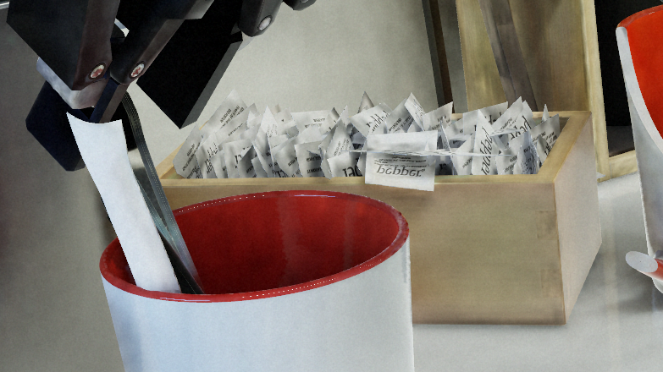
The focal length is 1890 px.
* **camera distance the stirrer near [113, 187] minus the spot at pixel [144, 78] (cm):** -9.4
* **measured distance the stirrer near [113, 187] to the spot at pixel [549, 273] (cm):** 29.5
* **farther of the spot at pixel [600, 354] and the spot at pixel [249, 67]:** spot at pixel [249, 67]
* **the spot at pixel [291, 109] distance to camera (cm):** 97.2
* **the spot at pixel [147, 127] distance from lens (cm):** 93.5
